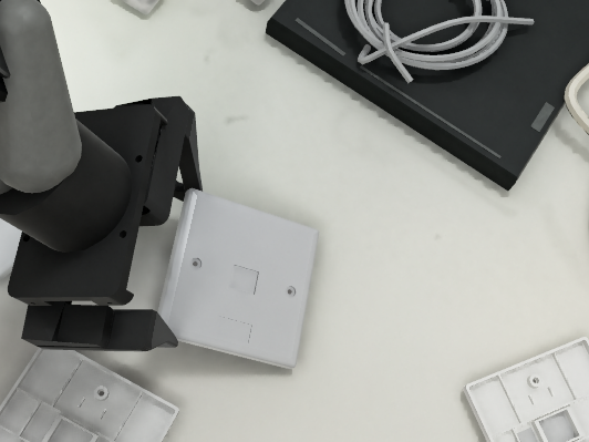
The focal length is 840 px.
What's the depth of the grey coiled cable in this frame, in inches? Format: JSON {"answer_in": 22.6}
Measure the white faceplate @ (251,289) to the grey coiled cable @ (376,33), straight line. In inches, please. Format: JSON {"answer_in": 7.9}
How wide must the gripper open to fit around the white faceplate @ (251,289), in inches? Format: JSON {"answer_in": 3.5}
